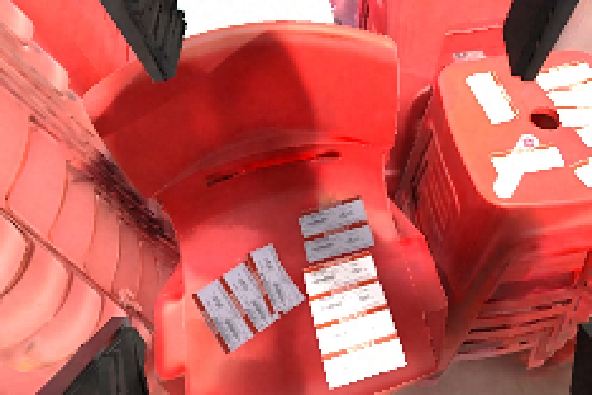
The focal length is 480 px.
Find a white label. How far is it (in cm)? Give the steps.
Location: (337, 236)
Edges: (306, 250), (371, 232)
Size in pixels = sqrt((371 - 306)^2 + (250 - 232)^2) = 67 px
Actual size ≈ 9.3 cm
Depth = focal length * actual size / size in pixels = 480 * 9.3 / 67 = 66.6 cm
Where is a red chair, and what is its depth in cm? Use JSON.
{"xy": [302, 87], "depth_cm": 56.6}
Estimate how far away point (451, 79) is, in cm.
75.2
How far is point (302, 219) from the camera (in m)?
0.686
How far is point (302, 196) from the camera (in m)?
0.704
